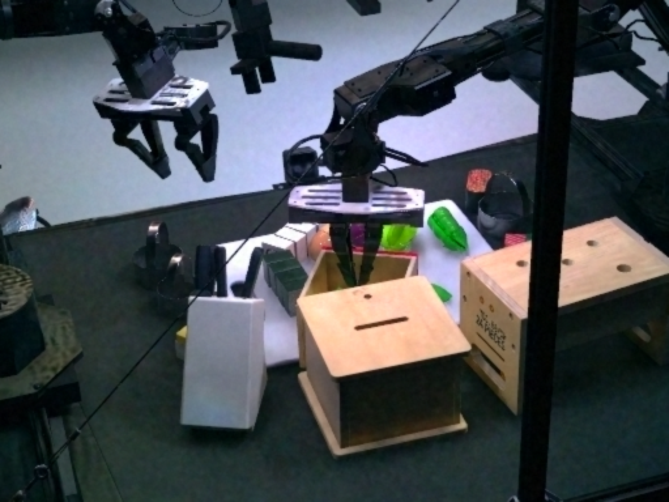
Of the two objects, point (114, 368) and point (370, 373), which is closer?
point (370, 373)

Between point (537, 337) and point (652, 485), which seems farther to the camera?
point (652, 485)

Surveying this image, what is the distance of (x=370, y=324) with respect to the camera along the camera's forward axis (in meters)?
1.462

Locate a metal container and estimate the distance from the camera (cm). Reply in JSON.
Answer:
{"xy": [145, 272], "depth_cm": 171.2}

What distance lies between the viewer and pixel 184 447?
146.8cm

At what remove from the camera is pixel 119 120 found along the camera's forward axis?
1515mm

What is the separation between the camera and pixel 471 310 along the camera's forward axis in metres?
1.534

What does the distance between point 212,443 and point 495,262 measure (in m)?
0.369

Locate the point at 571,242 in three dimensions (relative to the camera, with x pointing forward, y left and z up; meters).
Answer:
(1.551, -0.268, 0.010)

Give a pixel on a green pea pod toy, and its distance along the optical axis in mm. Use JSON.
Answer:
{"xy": [440, 216], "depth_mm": 1786}

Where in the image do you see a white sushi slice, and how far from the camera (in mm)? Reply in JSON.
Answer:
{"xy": [294, 235], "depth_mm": 1743}

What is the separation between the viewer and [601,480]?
1.406 meters

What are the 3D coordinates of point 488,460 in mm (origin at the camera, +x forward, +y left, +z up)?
(1437, -161, -220)

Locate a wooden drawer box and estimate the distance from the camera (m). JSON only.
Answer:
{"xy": [393, 387], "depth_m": 1.421}

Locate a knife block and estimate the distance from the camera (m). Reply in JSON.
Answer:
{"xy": [226, 378], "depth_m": 1.457}

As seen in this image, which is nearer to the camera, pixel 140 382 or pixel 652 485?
pixel 652 485

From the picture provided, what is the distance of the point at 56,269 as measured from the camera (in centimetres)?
177.3

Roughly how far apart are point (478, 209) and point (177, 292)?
415 mm

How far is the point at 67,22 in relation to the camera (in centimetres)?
138.7

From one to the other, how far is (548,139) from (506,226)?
69.0cm

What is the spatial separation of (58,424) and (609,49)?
1153 mm

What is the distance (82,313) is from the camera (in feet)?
5.540
